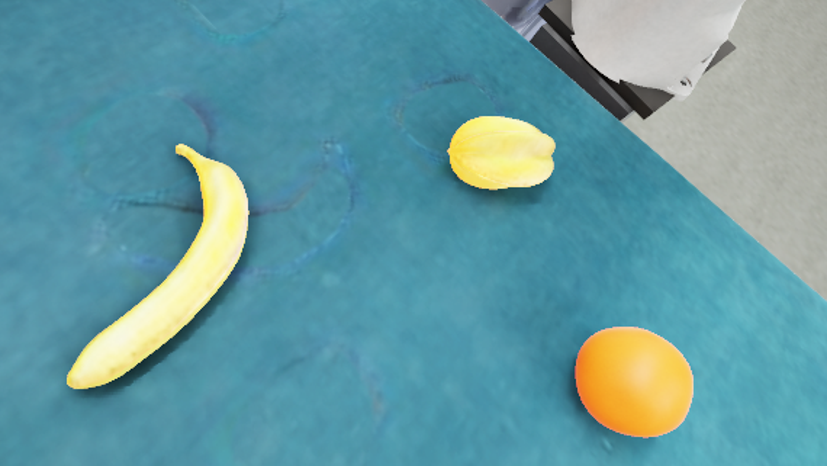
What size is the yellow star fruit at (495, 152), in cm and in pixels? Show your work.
Physical size ≈ 9.5 cm
Endpoints: (448, 152), (552, 152)
Apparent size = 552 − 448 = 104 px
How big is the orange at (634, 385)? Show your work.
Physical size ≈ 7.3 cm
Endpoints: (634, 328), (634, 436)
Apparent size = 436 − 328 = 108 px
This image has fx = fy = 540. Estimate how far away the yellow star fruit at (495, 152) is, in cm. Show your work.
Distance = focal length × physical size ÷ apparent size = 540 × 9.5 ÷ 104 = 49.3 cm
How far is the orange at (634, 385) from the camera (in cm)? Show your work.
Distance = focal length × physical size ÷ apparent size = 540 × 7.3 ÷ 108 = 36.5 cm
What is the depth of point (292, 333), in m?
0.394
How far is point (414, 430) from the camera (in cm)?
38.3
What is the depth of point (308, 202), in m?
0.447
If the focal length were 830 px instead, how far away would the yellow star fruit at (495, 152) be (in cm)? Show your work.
Distance = focal length × physical size ÷ apparent size = 830 × 9.5 ÷ 104 = 75.8 cm
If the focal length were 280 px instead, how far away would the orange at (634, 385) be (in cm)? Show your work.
Distance = focal length × physical size ÷ apparent size = 280 × 7.3 ÷ 108 = 18.9 cm
